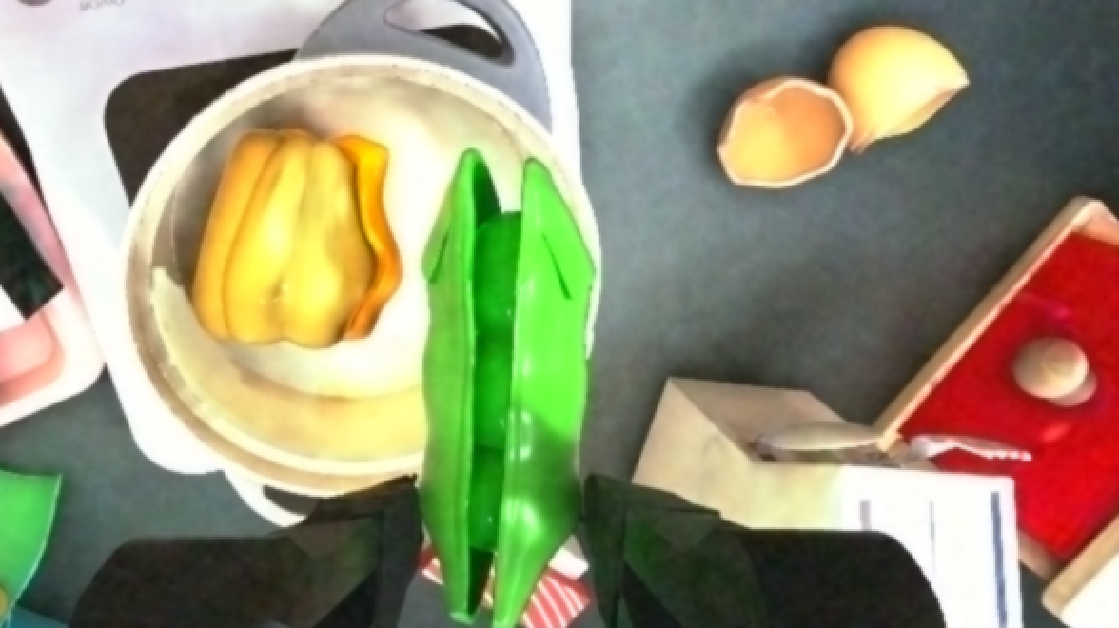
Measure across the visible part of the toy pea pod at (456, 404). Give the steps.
Physical size ≈ 8.6 cm
Opposite edges: (453, 618), (460, 154)
Apparent size = sqrt((460 - 453)^2 + (618 - 154)^2) = 464 px
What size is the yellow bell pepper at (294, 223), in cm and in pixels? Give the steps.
Physical size ≈ 5.1 cm
Opposite edges: (274, 342), (310, 138)
Apparent size = sqrt((310 - 274)^2 + (342 - 138)^2) = 207 px
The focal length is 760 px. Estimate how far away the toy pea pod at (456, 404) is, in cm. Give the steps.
Depth = focal length * physical size / apparent size = 760 * 8.6 / 464 = 14.1 cm
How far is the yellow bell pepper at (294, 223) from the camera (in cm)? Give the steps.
Depth = focal length * physical size / apparent size = 760 * 5.1 / 207 = 18.7 cm
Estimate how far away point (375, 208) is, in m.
0.196
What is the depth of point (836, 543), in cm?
8.6
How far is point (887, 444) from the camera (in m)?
0.355
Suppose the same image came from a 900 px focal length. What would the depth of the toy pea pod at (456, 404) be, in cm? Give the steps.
Depth = focal length * physical size / apparent size = 900 * 8.6 / 464 = 16.7 cm
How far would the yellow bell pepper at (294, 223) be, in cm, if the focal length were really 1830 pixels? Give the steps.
Depth = focal length * physical size / apparent size = 1830 * 5.1 / 207 = 45.1 cm
